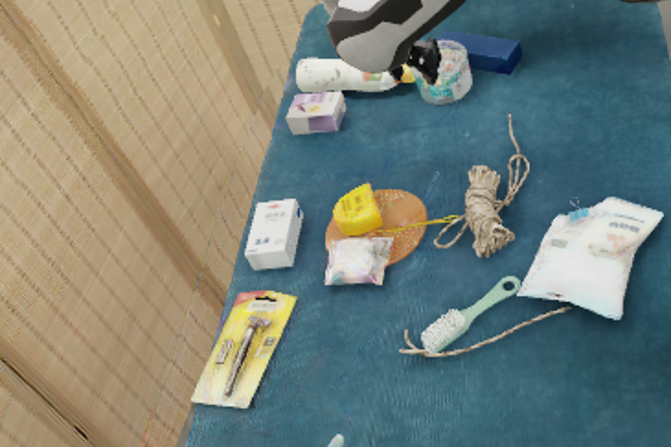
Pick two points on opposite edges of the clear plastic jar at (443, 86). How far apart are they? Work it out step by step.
Real size ≈ 9.3 cm
Endpoints: (420, 93), (472, 78)
Apparent size = √((472 - 420)² + (93 - 78)²) = 54 px
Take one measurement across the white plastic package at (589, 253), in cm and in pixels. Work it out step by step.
Real size ≈ 12.7 cm
Endpoints: (545, 235), (630, 270)
Apparent size = √((630 - 545)² + (270 - 235)²) = 92 px
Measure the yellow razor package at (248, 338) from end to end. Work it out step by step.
Real size ≈ 18.3 cm
Endpoints: (218, 404), (270, 290)
Apparent size = √((270 - 218)² + (404 - 290)²) = 125 px
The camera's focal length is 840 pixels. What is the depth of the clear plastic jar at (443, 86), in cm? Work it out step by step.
Depth = focal length × real size / apparent size = 840 × 9.3 / 54 = 144.7 cm
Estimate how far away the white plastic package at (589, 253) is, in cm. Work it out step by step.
Depth = focal length × real size / apparent size = 840 × 12.7 / 92 = 116.0 cm
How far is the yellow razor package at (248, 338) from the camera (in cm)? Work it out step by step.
Depth = focal length × real size / apparent size = 840 × 18.3 / 125 = 123.0 cm
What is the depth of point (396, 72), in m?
1.264
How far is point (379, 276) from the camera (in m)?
1.201
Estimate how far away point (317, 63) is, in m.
1.530
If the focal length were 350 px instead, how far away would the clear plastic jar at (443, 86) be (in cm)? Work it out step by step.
Depth = focal length × real size / apparent size = 350 × 9.3 / 54 = 60.3 cm
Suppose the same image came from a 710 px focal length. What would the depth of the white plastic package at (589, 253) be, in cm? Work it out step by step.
Depth = focal length × real size / apparent size = 710 × 12.7 / 92 = 98.0 cm
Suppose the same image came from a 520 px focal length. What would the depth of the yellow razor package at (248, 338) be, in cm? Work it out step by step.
Depth = focal length × real size / apparent size = 520 × 18.3 / 125 = 76.1 cm
